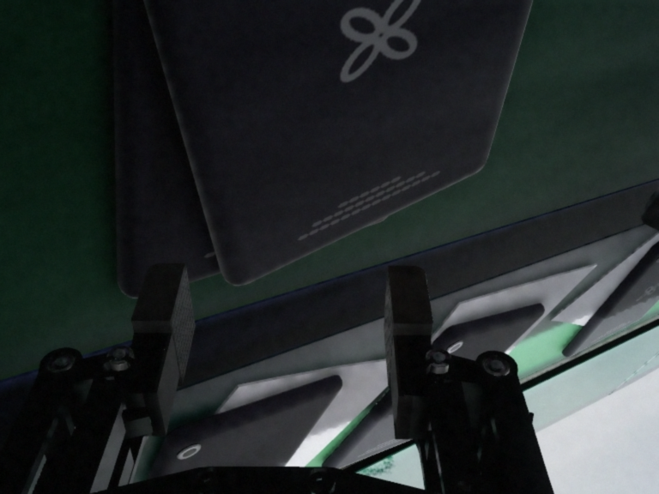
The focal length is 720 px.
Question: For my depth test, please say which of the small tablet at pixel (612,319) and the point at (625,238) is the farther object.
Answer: small tablet at pixel (612,319)

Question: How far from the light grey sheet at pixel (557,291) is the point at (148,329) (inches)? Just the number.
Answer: 19.4

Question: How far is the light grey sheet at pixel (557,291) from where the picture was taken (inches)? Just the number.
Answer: 22.8

